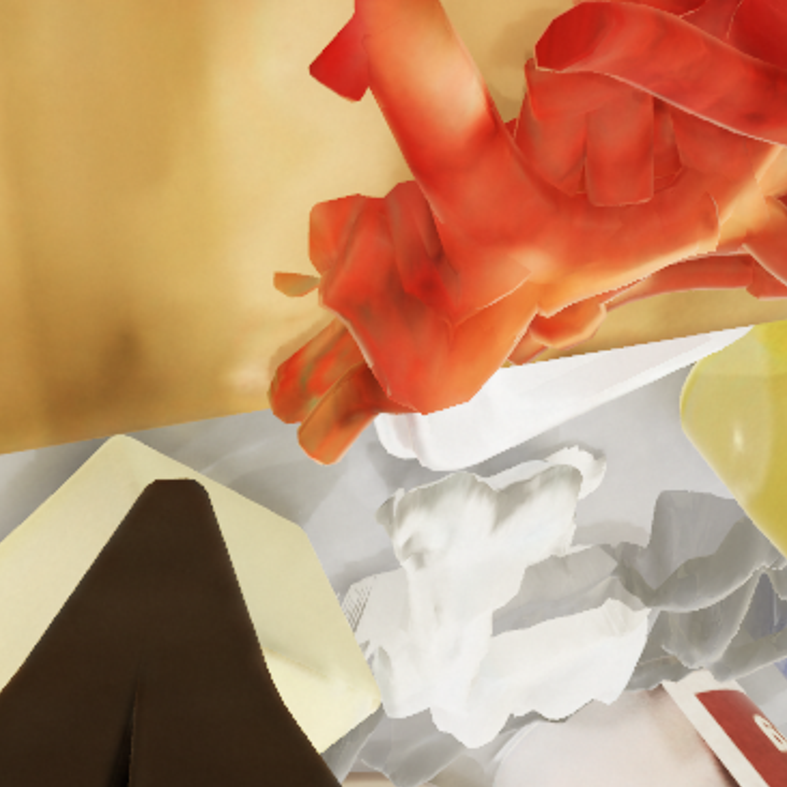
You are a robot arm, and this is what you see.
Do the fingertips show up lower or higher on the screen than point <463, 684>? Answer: Higher
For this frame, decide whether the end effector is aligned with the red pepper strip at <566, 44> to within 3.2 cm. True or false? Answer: False
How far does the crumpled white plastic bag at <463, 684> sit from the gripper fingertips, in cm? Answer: 33.9 cm
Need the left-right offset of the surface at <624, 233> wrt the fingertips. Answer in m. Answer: Right 0.046 m
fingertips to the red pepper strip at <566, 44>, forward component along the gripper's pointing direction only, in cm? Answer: 1.6 cm
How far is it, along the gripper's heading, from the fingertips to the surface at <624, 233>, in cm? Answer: 3.4 cm
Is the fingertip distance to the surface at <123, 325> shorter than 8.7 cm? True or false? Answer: True
